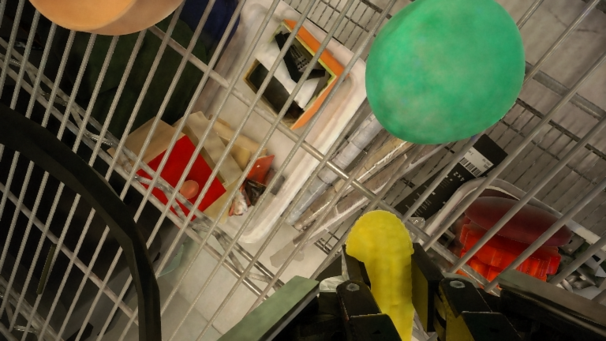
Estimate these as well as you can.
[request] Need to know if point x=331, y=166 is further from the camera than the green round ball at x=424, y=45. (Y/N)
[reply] Y
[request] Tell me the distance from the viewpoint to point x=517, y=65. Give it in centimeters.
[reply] 13.4 centimeters
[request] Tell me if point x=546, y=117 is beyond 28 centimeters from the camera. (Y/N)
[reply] N
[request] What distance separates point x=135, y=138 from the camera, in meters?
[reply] 0.517 meters
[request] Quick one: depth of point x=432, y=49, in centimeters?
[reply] 13.0 centimeters
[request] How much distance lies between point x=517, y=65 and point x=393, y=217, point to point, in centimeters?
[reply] 7.7 centimeters
